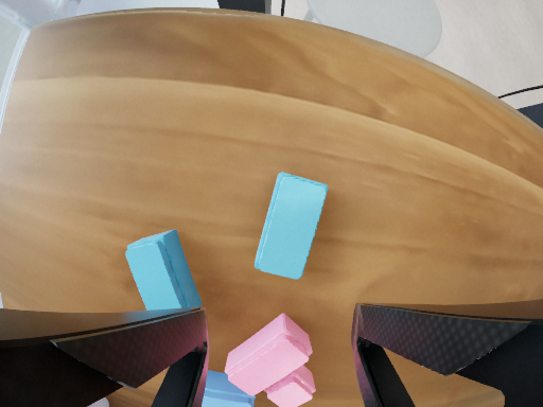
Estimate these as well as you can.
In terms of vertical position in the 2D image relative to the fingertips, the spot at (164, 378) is further down.
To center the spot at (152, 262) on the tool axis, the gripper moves 52 mm to the left and 13 mm up.
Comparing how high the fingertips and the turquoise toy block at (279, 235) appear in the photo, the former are lower.
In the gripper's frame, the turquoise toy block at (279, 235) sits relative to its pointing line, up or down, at 25 mm up.
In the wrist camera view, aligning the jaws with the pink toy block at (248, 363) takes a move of 14 mm to the left and 35 mm down.
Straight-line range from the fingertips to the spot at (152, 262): 61 mm.
